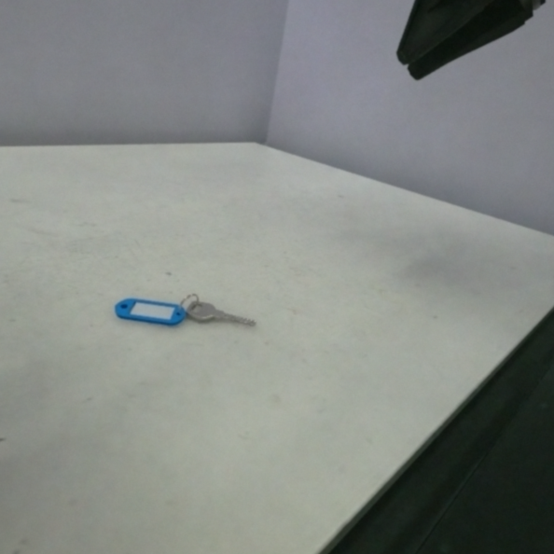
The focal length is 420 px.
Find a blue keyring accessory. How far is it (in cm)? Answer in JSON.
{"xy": [162, 315], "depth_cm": 28.6}
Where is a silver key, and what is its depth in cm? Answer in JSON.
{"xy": [207, 311], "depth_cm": 29.9}
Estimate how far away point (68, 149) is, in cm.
69.3
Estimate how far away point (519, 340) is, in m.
0.327
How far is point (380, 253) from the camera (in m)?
0.457
